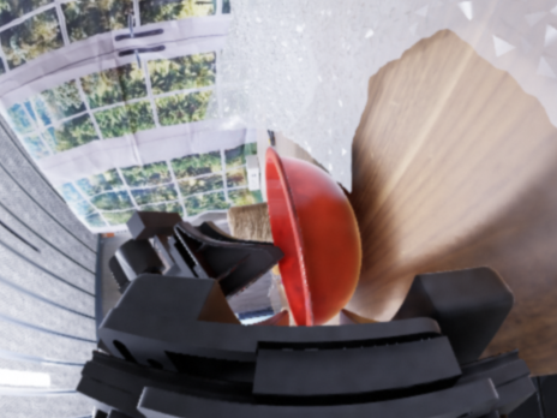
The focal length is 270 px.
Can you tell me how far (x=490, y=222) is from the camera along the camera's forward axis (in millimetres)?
74

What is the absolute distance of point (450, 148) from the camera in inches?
3.49

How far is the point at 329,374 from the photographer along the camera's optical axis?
0.104 ft

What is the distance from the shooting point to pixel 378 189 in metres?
0.155

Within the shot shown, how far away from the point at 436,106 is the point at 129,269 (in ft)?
1.215

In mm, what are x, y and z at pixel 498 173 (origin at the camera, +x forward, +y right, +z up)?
(67, 71, 11)

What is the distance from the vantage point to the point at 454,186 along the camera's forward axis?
0.298ft

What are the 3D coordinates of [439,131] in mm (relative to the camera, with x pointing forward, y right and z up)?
(93, 65, 31)

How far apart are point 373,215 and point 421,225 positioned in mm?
51

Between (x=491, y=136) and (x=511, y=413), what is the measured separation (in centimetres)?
54.6

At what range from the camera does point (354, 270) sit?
177 millimetres

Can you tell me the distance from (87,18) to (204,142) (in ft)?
1.836

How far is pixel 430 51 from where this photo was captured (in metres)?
0.085

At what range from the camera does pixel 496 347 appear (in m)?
0.071

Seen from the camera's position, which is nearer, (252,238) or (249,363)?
(249,363)

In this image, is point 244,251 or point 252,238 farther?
point 252,238

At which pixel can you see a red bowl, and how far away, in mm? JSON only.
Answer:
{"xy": [312, 285], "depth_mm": 157}
